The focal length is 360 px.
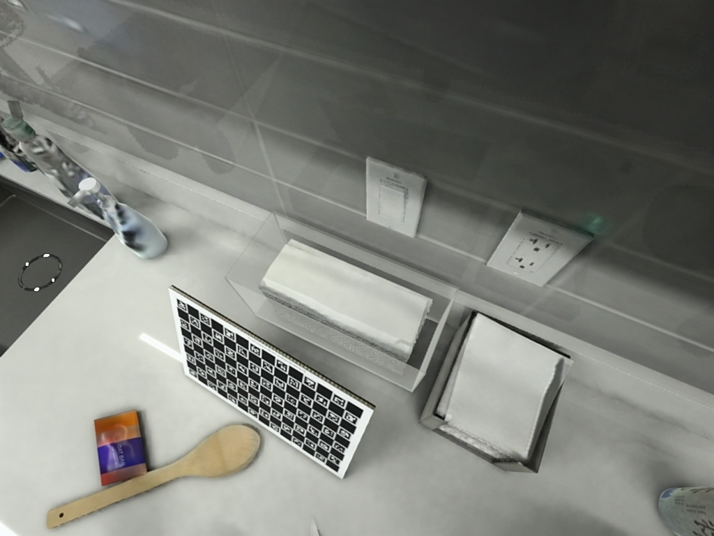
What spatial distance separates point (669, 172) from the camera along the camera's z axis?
26.4 cm

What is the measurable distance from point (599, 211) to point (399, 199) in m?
0.196

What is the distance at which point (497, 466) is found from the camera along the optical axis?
0.530m

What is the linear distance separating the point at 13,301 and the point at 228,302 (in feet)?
2.025

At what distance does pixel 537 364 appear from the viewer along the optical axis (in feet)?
1.600

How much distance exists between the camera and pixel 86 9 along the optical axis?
407mm

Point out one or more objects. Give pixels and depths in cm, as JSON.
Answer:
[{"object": "checkered calibration board", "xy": [223, 352], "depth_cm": 49.5}, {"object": "soap bottle", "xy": [143, 241], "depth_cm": 66.0}, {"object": "napkin", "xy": [449, 391], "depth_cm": 49.2}, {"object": "napkins", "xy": [491, 379], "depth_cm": 49.5}, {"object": "folded paper towels", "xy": [362, 310], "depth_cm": 51.0}]

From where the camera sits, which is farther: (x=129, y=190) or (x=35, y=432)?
(x=129, y=190)

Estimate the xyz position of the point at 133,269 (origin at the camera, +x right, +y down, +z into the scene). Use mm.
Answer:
(-435, 2, 699)

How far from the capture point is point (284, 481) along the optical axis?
1.741ft

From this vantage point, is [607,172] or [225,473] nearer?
[607,172]

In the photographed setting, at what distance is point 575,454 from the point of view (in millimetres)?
537

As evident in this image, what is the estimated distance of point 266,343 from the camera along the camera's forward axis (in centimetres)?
43.5

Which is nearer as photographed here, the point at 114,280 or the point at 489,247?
the point at 489,247

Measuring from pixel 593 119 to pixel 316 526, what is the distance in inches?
22.69

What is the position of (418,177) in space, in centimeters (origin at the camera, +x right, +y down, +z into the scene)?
(6.5, -9.6, 38.0)

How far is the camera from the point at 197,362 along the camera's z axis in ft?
1.815

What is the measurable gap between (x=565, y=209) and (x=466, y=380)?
26.7 centimetres
